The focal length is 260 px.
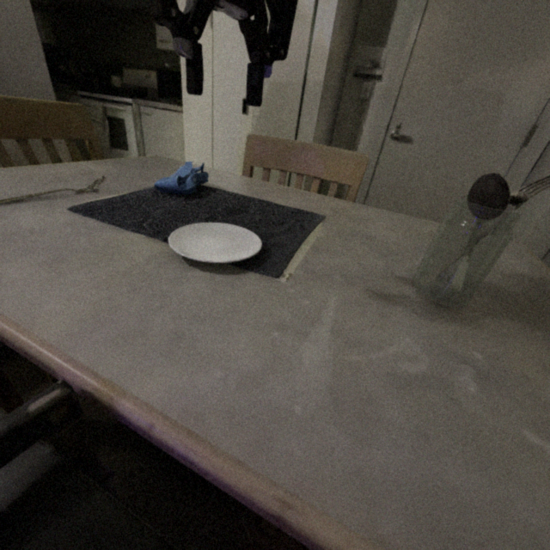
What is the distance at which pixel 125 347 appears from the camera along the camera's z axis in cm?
22.6

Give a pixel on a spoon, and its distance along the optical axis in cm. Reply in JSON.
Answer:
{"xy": [494, 185], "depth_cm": 28.0}

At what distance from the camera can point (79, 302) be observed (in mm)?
266

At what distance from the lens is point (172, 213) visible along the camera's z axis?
0.500 metres

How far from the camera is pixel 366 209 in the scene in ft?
2.362

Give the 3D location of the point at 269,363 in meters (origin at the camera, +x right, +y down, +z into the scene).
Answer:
(-0.005, 0.080, 0.231)

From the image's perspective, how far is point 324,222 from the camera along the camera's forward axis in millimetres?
580

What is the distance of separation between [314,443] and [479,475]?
0.114m

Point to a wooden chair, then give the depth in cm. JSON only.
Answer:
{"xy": [54, 122], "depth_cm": 76.6}

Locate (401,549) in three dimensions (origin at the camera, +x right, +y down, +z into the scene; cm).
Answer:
(6.9, 14.9, 13.9)

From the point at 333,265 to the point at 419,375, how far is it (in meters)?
0.205

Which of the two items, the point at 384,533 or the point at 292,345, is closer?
the point at 384,533

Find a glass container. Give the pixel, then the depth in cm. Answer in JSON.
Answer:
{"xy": [482, 235], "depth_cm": 29.5}

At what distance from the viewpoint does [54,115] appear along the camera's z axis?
30.08 inches

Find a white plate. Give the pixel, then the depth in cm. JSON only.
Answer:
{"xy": [218, 249], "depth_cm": 38.9}

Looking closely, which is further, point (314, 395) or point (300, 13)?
point (300, 13)

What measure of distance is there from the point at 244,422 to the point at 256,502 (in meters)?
0.045

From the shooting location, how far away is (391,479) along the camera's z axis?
167 millimetres

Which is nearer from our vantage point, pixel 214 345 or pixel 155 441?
pixel 155 441

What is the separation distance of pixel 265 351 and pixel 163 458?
816mm

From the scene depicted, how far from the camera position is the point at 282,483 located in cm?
15.7
